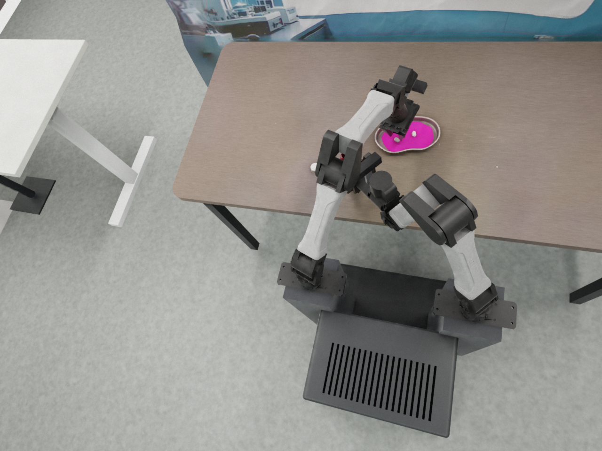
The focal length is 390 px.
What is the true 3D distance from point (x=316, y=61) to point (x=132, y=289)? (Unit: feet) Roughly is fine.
Approximately 5 feet
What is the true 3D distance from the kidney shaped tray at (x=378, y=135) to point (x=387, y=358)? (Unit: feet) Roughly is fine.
Approximately 2 feet
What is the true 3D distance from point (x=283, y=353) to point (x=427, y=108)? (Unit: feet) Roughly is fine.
Approximately 4 feet
